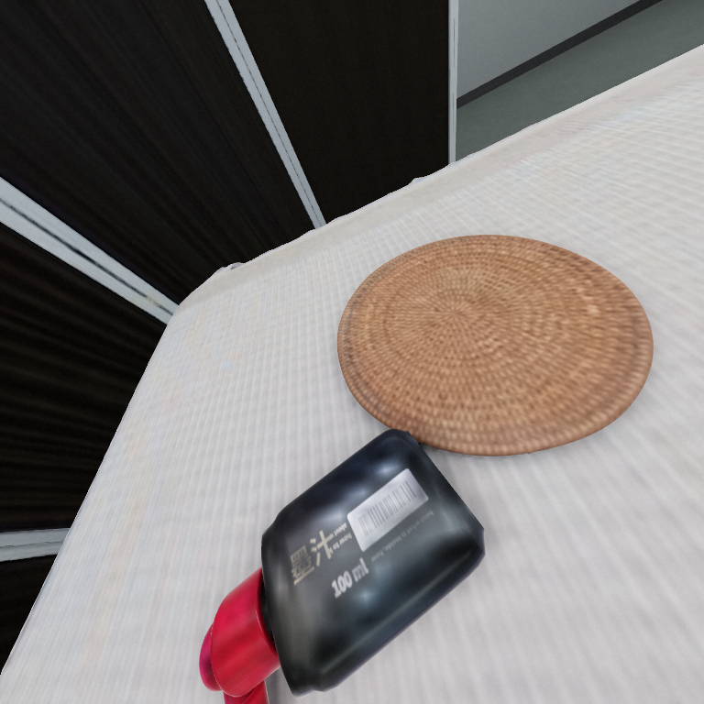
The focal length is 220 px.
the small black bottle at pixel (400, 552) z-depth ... 2.7 inches
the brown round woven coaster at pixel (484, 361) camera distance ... 4.5 inches
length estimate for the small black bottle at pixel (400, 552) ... 2.9 inches
